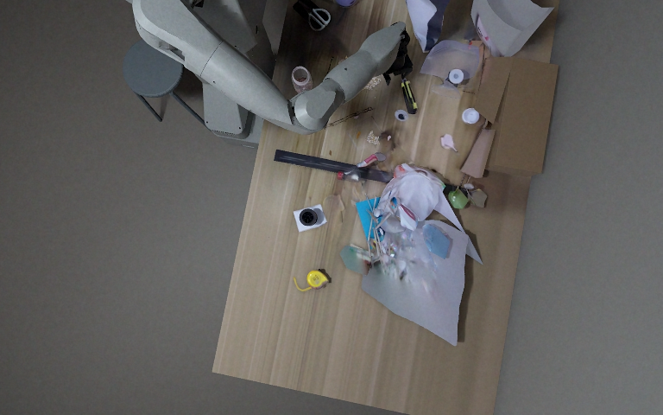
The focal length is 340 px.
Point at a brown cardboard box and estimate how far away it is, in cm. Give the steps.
Position in the image: (521, 146)
Edge pixels: (500, 171), (523, 58)
Size in the image = √((523 - 500)² + (171 - 58)²) = 115 px
True size ≈ 44.0 cm
Depth = focal length · true size / size in the image = 340 · 44.0 / 115 = 130.1 cm
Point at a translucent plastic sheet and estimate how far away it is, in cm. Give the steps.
Position in the image: (455, 53)
Edge pixels: (428, 55), (478, 65)
Size in the image = √((478 - 428)² + (65 - 55)²) = 51 px
True size ≈ 20.9 cm
Depth = focal length · true size / size in the image = 340 · 20.9 / 51 = 139.3 cm
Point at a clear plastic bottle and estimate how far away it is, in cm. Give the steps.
Position in the image: (354, 175)
Edge pixels: (347, 180), (380, 152)
Size in the image = √((380 - 347)² + (180 - 152)²) = 43 px
True size ≈ 17.3 cm
Depth = focal length · true size / size in the image = 340 · 17.3 / 43 = 136.8 cm
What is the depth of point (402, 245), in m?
1.338
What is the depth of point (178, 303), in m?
2.139
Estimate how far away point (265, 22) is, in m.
2.234
